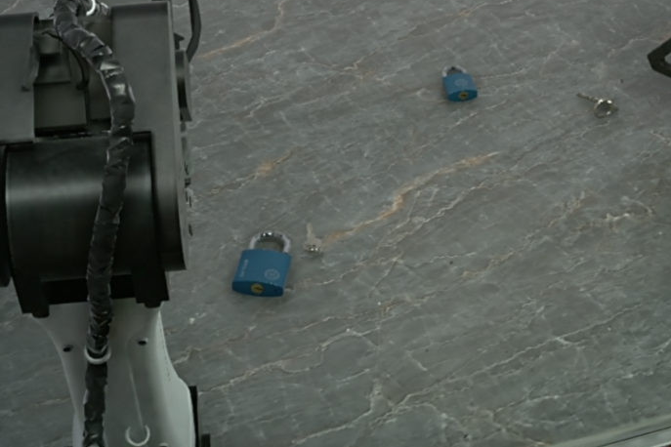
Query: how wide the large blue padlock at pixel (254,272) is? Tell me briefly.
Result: The large blue padlock at pixel (254,272): about 4 cm.
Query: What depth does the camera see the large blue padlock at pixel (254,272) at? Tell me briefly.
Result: It's about 126 cm away.
